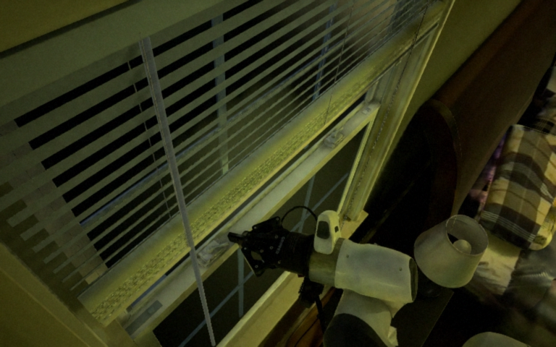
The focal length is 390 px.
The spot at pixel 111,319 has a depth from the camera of 45.3 centimeters.
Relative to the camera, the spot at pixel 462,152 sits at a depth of 145.7 centimeters.
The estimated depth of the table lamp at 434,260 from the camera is 133.4 centimeters.
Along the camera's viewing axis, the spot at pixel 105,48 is 25.0 centimeters out.
